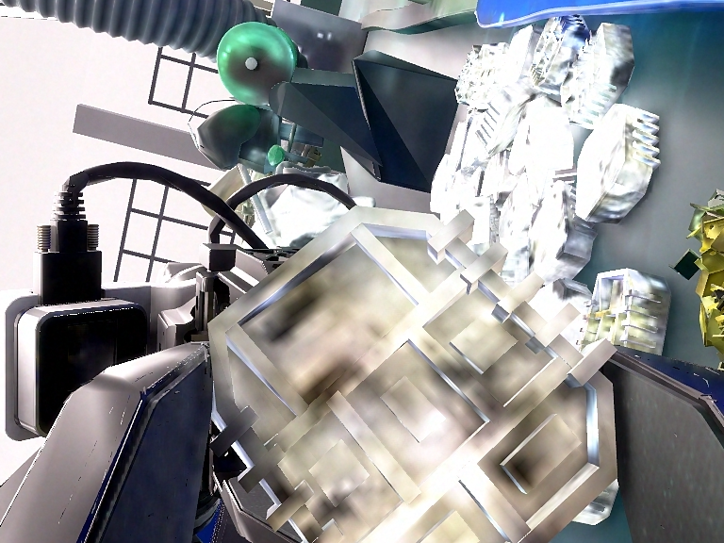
Operator: Depth order question: does the spot at column 403, row 262 come after the white block at column 616, row 164 going away from the camera? Write 1 for yes and 0 for no.
Robot: 0
Operator: What's the z-distance of the spot at column 139, row 370 from the camera? [mm] Number only.
Robot: 83
Operator: Of the spot at column 531, row 94 and the spot at column 406, row 451, is the latter farther from the camera? Write 1 for yes and 0 for no.
Robot: 0
Operator: Give me the range from the camera to the spot at column 467, row 417. [mm] Number only.
Robot: 97
Operator: Determine the distance from the spot at column 139, row 370 to the white block at column 616, row 164. [mm] Number only.
Robot: 277
Operator: I'd like to know the distance between the spot at column 406, row 451 and the spot at column 270, row 322. [mm] Number only.
Robot: 24
Operator: Compute the depth of the spot at column 270, row 322 in camera coordinates. [mm] Number only.
Robot: 100
